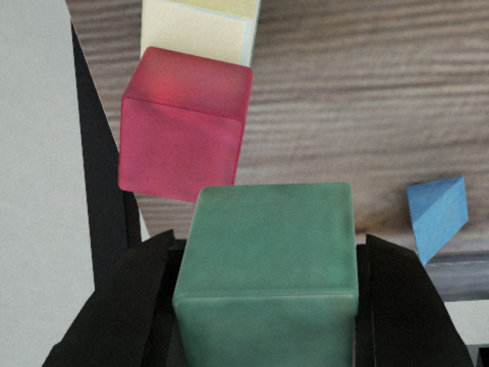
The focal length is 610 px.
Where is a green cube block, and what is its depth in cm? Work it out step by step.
Pixel: (253, 330)
Opposite edges: (173, 296), (358, 292)
Size in pixels = √((358 − 173)² + (296 − 292)²) = 185 px
Actual size ≈ 2.9 cm
Distance = focal length × actual size ÷ size in pixels = 610 × 2.9 ÷ 185 = 9.6 cm
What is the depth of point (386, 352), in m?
0.09
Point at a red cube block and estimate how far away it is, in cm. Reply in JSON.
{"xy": [168, 110], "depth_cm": 14.7}
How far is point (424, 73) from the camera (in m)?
0.27
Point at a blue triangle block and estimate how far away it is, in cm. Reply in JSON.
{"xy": [429, 223], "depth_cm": 29.4}
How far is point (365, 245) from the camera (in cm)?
10.9
